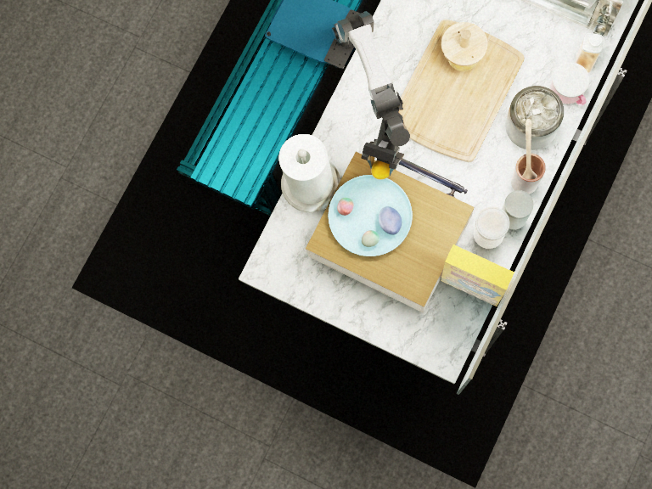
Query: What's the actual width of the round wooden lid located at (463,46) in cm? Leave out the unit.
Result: 14
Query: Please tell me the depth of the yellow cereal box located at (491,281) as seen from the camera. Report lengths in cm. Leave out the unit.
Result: 276
